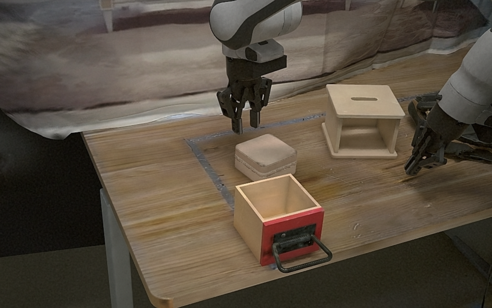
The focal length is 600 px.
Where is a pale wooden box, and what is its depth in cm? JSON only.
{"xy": [377, 116], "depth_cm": 129.2}
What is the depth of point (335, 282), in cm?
225.3
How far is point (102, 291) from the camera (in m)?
2.16
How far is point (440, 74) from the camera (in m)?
1.76
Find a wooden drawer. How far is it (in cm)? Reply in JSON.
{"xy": [272, 238], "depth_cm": 101.1}
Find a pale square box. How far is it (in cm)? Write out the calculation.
Location: (271, 157)
Edge pixels: (235, 162), (296, 151)
Size in pixels = √((296 − 235)² + (162 − 151)²) = 62 px
True size ≈ 13.3 cm
Depth = focal length × true size ÷ size in pixels = 600 × 13.3 ÷ 62 = 128.7 cm
